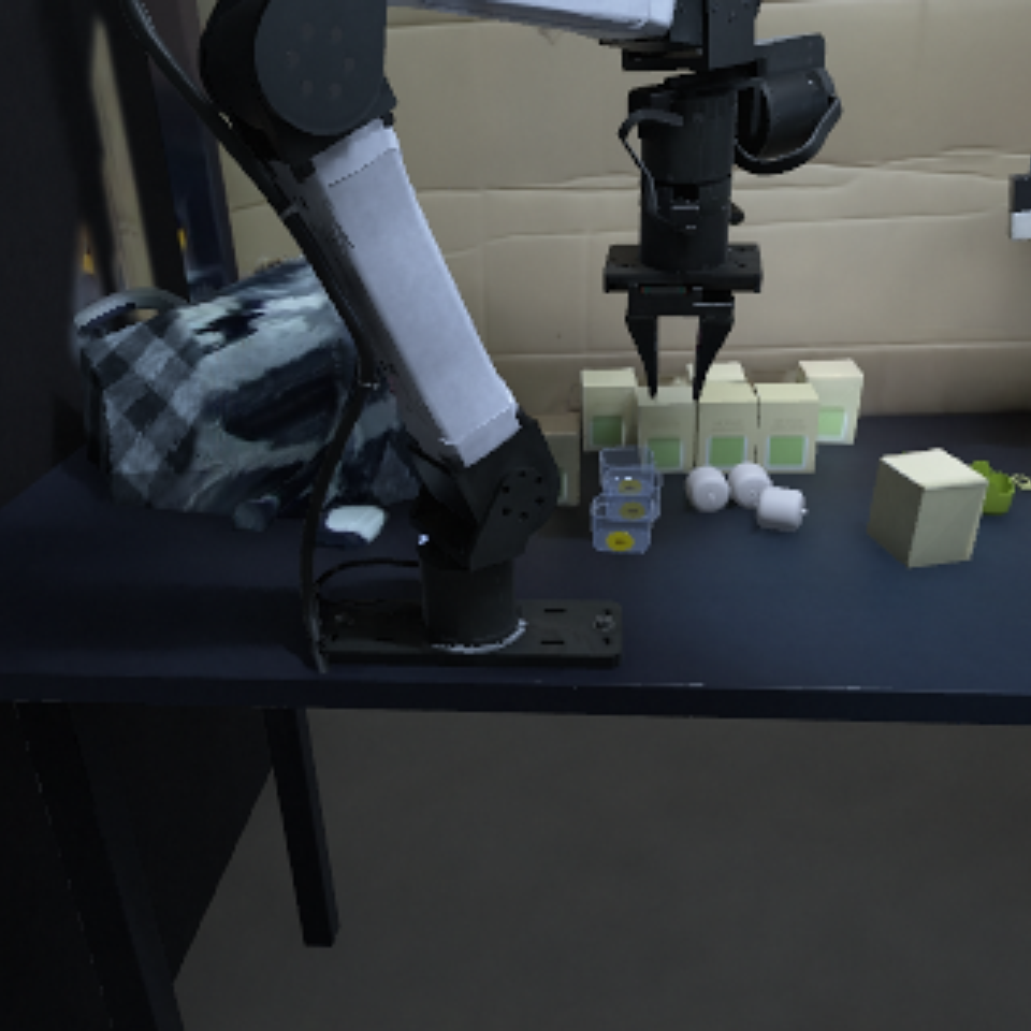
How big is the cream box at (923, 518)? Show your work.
True size: about 9.4 cm
Edge pixels: (913, 566), (939, 448)
Apparent size = sqrt((939 - 913)^2 + (566 - 448)^2) = 121 px
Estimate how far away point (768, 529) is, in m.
0.794
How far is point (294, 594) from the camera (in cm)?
74.4
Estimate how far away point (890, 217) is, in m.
0.930
